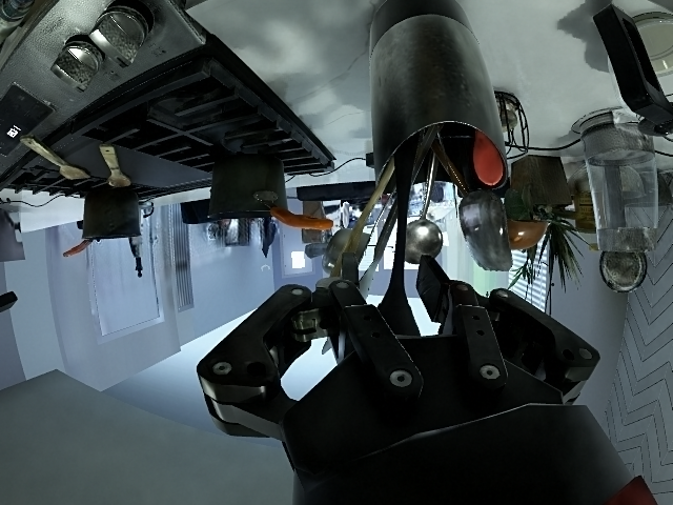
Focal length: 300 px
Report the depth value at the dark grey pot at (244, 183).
52.2 centimeters
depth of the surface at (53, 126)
27.4 centimeters
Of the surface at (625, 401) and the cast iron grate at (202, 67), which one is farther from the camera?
the surface at (625, 401)
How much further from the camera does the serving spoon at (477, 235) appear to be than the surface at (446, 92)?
14.8 centimeters
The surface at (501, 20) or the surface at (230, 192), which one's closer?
the surface at (501, 20)
